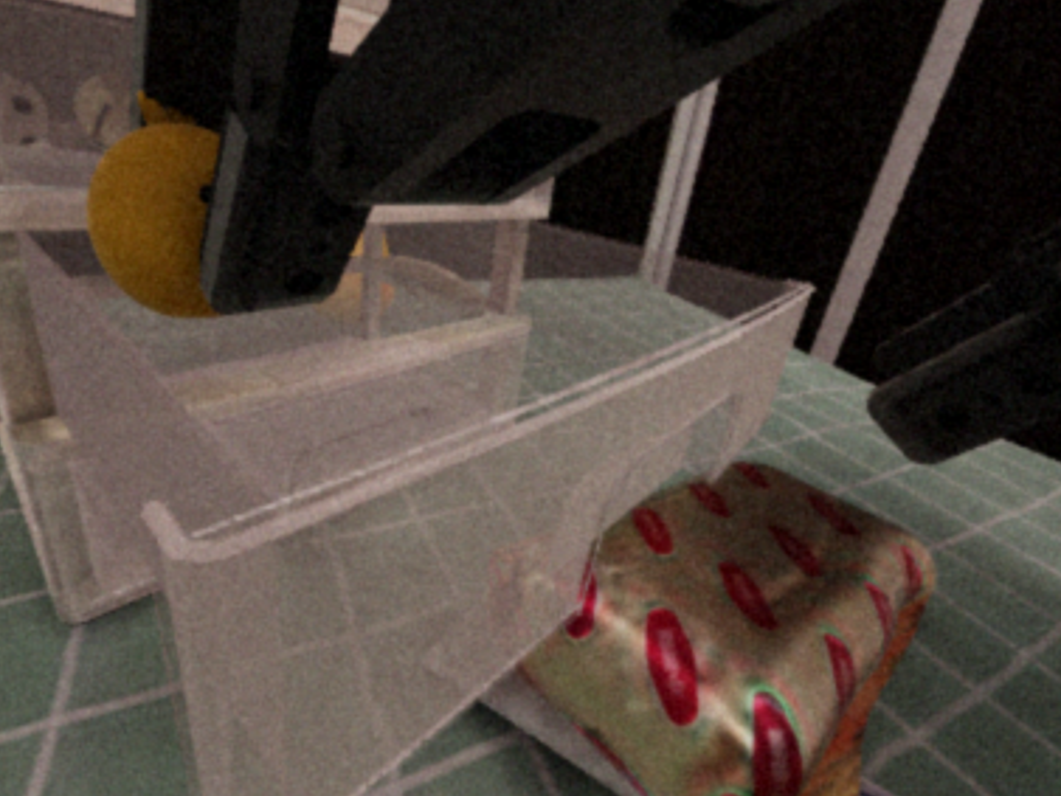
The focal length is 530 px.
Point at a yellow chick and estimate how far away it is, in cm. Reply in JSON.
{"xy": [161, 248], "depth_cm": 8.6}
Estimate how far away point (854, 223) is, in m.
0.97
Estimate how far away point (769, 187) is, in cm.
82.4
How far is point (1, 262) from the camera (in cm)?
13.1
